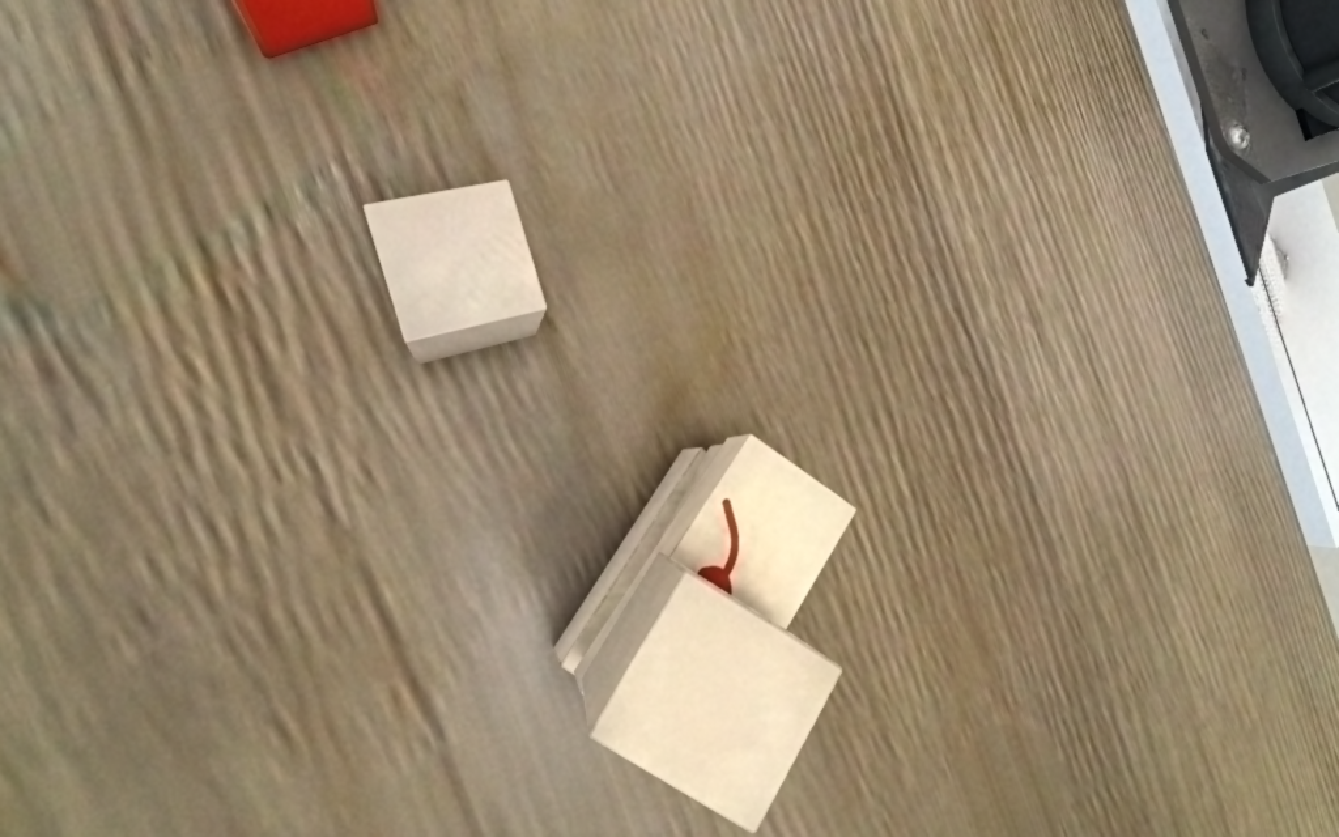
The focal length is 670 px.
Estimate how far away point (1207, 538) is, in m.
0.231
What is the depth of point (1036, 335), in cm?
21.6
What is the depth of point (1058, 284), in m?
0.220
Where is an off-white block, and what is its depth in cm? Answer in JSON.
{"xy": [714, 676], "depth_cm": 10.2}
